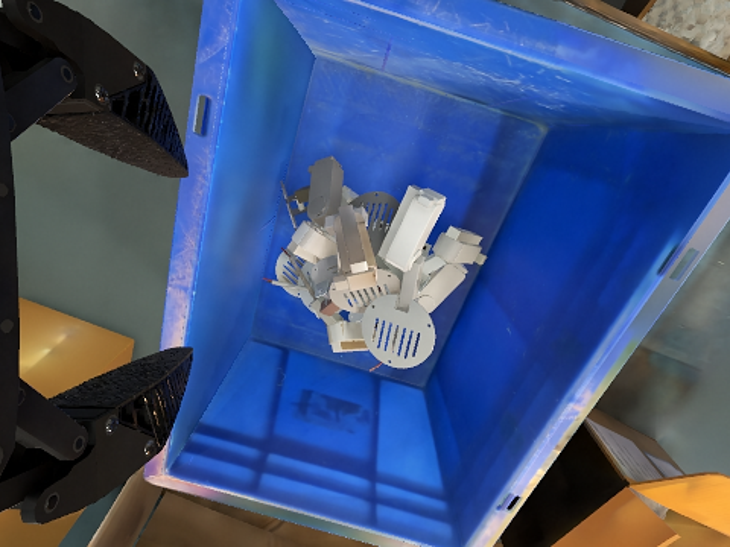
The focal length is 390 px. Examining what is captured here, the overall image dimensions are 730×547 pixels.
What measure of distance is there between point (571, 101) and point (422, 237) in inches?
5.46

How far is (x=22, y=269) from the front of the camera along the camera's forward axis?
48.3 cm

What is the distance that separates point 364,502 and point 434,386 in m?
0.187

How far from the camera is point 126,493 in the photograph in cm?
41.6

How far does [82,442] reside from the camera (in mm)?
97

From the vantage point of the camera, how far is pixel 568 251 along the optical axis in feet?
1.078

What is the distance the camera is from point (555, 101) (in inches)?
11.02

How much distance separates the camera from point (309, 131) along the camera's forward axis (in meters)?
0.413

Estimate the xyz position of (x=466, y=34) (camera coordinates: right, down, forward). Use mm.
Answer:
(49, -118, 195)

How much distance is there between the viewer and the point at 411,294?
0.371m

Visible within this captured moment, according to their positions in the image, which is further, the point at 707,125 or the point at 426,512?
the point at 426,512

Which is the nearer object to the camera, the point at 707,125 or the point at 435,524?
the point at 707,125

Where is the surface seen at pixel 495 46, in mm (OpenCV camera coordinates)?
(63, -113, 198)

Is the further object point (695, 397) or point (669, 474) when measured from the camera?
point (695, 397)

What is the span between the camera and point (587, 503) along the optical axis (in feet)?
1.440

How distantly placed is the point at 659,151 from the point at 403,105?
0.733 ft

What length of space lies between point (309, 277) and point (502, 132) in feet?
0.875
